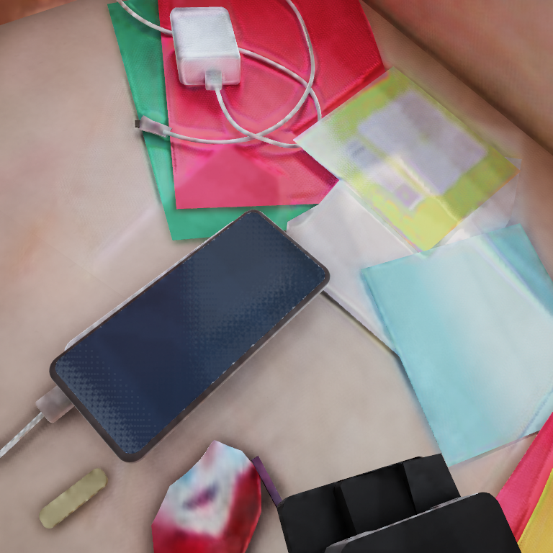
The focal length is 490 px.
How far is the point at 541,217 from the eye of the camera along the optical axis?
16.51 inches

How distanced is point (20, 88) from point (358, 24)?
335 mm

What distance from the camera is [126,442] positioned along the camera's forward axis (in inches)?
10.42

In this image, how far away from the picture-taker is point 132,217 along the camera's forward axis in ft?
1.253

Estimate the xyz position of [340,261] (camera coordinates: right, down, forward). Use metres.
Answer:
(0.048, -0.011, 0.373)

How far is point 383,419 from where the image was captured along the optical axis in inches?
12.80

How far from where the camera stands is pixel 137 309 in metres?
0.302

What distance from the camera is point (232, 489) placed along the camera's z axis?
280 mm

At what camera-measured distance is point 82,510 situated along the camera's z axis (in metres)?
0.284

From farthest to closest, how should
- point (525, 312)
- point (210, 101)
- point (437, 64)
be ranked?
point (437, 64) → point (210, 101) → point (525, 312)

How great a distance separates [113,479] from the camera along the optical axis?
0.293 metres

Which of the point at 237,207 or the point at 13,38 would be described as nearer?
the point at 237,207

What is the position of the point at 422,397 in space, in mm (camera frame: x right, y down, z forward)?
(98, 81, 331)

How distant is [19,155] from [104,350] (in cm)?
21.1

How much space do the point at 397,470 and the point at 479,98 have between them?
16.43 inches

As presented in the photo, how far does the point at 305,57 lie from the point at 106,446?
0.390m

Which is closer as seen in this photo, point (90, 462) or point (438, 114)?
point (90, 462)
